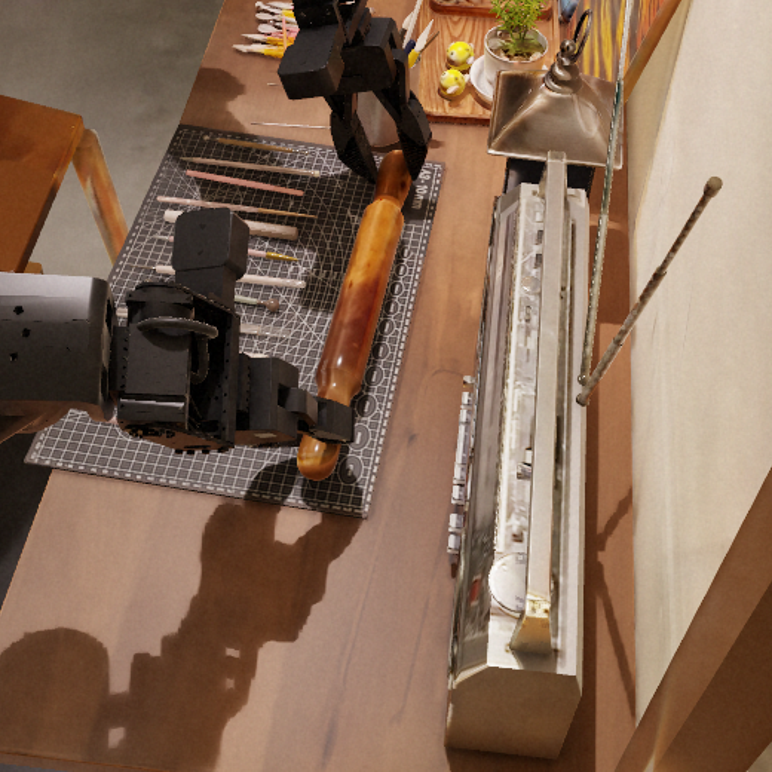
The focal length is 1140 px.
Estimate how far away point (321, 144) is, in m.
1.254
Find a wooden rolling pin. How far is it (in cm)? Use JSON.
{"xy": [361, 315], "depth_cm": 103.9}
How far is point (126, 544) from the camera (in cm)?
93.7
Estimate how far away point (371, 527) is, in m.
0.959
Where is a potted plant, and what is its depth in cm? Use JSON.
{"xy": [506, 49], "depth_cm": 128.6}
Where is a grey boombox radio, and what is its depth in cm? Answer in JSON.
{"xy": [523, 340], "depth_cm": 90.5}
